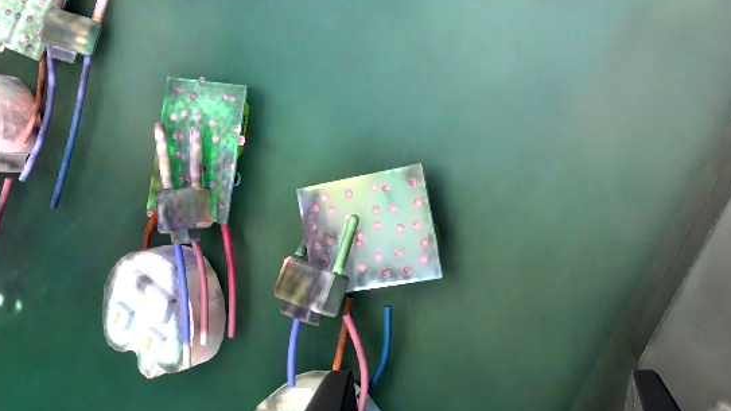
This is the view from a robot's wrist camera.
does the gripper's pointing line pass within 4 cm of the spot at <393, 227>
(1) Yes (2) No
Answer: 2
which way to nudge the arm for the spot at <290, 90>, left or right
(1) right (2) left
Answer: 2
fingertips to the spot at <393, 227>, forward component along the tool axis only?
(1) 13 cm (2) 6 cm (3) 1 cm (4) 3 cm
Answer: 1
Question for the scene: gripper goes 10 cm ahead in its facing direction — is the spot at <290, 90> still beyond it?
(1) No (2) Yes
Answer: 2
